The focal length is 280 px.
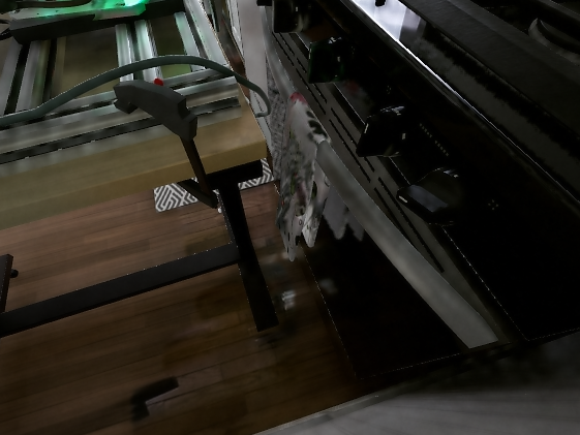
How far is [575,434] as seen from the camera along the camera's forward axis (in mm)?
198

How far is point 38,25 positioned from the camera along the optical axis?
0.325 metres

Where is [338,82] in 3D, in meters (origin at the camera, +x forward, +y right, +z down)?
(0.413, 0.064, -0.185)

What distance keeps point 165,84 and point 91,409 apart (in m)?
1.084

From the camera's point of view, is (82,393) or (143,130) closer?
(143,130)

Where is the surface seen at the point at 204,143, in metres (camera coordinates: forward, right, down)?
(0.287, -0.091, -0.074)

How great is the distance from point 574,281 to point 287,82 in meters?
0.432

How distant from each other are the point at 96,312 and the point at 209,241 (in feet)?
1.698

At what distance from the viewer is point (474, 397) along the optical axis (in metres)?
0.420

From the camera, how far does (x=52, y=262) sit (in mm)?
1116

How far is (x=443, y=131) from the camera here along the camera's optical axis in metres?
0.245

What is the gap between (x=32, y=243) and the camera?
1.170 metres

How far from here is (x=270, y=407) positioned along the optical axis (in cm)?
83.6

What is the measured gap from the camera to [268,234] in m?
1.217

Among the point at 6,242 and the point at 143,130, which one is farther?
the point at 6,242

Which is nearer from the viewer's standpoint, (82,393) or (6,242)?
(82,393)

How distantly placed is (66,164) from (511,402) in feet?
1.854
